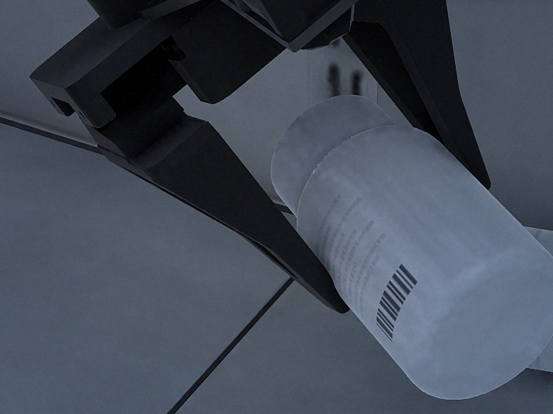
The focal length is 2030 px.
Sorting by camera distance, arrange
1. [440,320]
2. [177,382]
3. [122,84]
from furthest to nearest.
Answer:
[177,382], [122,84], [440,320]

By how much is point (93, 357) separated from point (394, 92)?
0.687ft

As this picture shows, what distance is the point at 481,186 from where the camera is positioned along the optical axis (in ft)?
1.795

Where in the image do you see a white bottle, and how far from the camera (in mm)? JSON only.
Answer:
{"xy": [405, 224], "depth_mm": 530}

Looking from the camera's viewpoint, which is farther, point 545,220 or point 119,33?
point 545,220

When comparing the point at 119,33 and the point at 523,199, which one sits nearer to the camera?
the point at 119,33

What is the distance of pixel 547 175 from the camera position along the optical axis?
73.8cm

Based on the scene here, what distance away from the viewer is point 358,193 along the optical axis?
1.780 ft

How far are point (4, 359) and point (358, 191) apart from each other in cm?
23.6

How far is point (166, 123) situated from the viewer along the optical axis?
534 mm

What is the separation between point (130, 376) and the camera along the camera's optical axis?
0.728 meters

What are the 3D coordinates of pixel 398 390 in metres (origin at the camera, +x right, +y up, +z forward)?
(0.043, -0.065, 0.719)

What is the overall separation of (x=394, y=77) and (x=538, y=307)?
0.272 ft

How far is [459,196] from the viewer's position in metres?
0.535

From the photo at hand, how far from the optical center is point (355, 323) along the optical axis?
0.751 metres

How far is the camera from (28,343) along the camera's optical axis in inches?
29.29

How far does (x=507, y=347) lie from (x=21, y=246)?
302 mm

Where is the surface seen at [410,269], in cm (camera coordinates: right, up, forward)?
(3.5, -1.6, 52.2)
